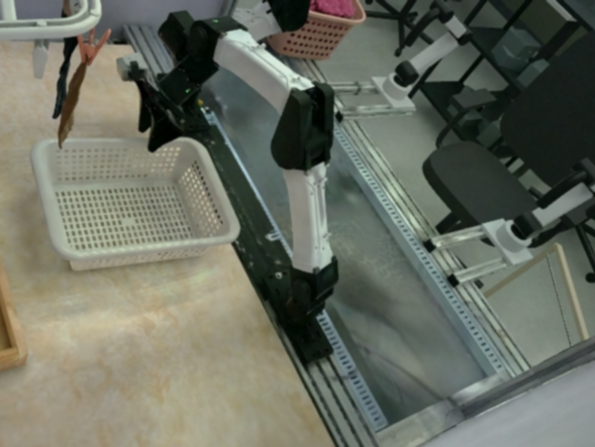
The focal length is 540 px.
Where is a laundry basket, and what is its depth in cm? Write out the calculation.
Pixel: (278, 44)
Edge pixels: (285, 55), (362, 7)
Size in the image = sqrt((362 - 285)^2 + (55 - 7)^2) = 91 px
Physical size: about 27.8 cm
Distance from the camera = focal length * physical size / size in the image = 540 * 27.8 / 91 = 165.0 cm
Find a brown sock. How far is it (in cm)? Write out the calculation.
Pixel: (65, 110)
Edge pixels: (60, 148), (79, 64)
Size in the image = sqrt((79 - 60)^2 + (148 - 64)^2) = 86 px
Physical size: about 10.6 cm
Distance from the camera = focal length * physical size / size in the image = 540 * 10.6 / 86 = 66.6 cm
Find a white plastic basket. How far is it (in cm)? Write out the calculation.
Pixel: (48, 148)
Edge pixels: (40, 207), (222, 184)
Size in the image = sqrt((222 - 40)^2 + (207 - 184)^2) = 183 px
Physical size: about 35.0 cm
Distance from the camera = focal length * physical size / size in the image = 540 * 35.0 / 183 = 103.3 cm
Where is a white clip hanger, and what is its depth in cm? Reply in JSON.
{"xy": [40, 55], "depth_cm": 57.9}
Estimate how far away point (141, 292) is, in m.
1.007
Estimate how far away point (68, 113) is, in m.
0.637
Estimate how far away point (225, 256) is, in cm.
113.2
